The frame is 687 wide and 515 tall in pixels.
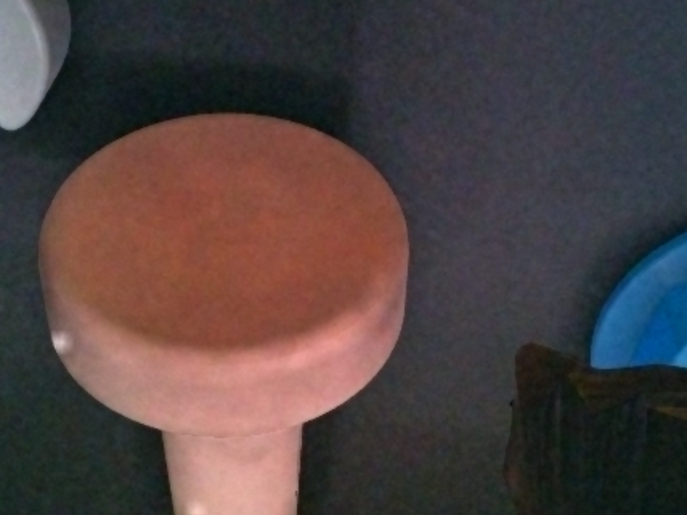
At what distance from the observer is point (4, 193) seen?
135 millimetres

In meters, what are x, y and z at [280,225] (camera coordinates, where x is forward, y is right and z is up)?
(0.113, -0.006, 0.003)

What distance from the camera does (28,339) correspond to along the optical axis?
0.476 ft

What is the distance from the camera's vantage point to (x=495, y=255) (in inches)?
5.35

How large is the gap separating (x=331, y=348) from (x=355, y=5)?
36 mm

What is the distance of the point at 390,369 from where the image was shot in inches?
5.70

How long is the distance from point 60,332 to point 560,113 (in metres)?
0.05

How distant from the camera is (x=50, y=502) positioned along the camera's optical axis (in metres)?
0.16

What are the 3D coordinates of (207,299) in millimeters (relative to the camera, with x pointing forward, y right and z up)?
(106, -12, -4)

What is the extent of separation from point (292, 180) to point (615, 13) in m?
0.03

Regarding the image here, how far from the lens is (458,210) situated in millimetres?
133

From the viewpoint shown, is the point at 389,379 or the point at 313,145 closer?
the point at 313,145

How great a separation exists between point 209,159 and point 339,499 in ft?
0.18

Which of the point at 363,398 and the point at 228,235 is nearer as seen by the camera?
the point at 228,235

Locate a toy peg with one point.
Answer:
(238, 344)

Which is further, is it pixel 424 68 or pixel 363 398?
pixel 363 398

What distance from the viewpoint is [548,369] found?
96 millimetres

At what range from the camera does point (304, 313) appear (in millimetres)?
105
